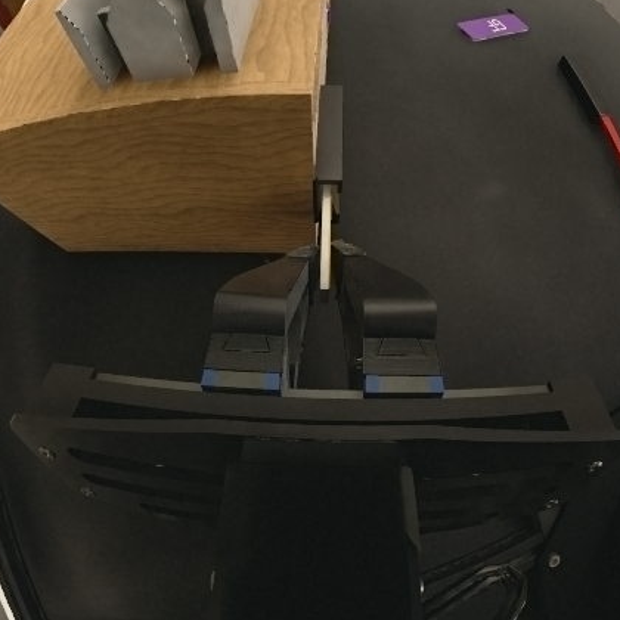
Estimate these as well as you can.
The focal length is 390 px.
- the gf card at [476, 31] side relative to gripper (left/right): right
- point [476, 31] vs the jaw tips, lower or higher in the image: higher
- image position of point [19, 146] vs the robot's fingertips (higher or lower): higher
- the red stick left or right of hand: right
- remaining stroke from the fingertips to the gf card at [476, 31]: 23.2cm
